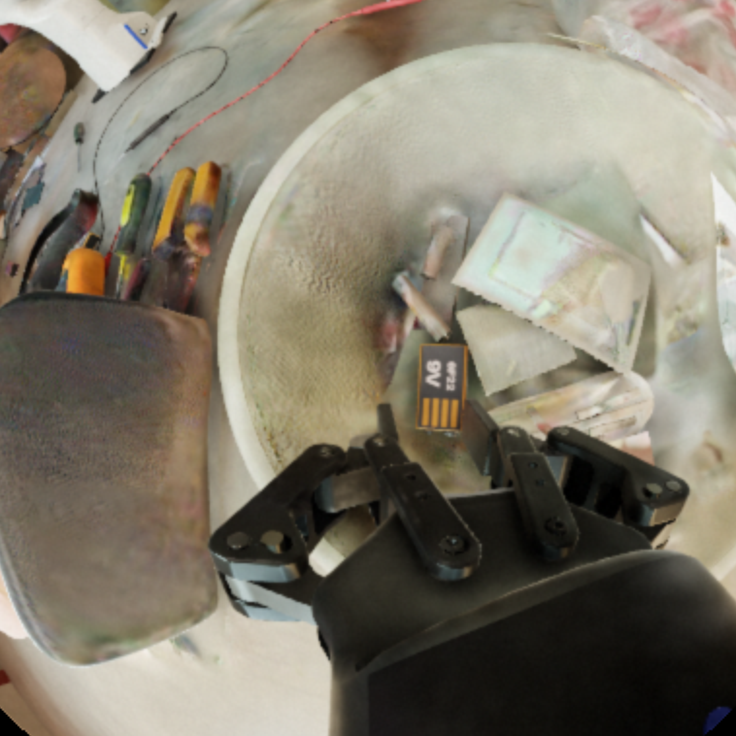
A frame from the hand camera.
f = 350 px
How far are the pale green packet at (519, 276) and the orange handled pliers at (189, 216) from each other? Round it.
Approx. 10 inches.
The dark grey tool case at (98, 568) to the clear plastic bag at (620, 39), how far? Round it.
Approx. 17 inches.
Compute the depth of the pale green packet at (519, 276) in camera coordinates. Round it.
Approx. 6 inches.
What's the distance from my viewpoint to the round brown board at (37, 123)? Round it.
Approx. 17 inches.
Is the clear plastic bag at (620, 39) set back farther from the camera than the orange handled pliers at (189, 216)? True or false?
False.
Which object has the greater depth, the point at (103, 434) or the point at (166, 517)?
The point at (166, 517).
